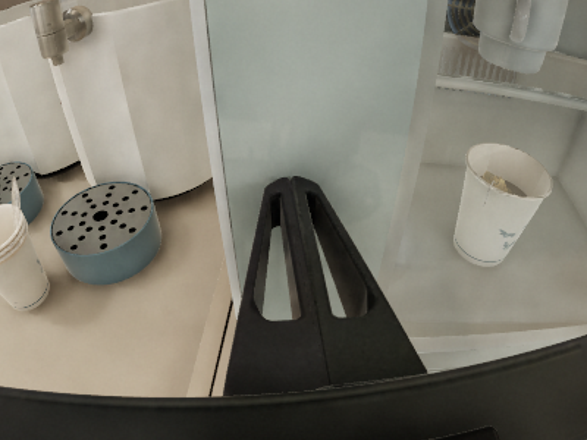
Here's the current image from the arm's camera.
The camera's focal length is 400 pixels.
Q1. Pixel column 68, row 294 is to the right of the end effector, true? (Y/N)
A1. N

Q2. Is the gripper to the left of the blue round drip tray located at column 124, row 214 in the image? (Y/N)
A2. N

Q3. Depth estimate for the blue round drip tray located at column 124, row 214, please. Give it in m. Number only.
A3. 0.395

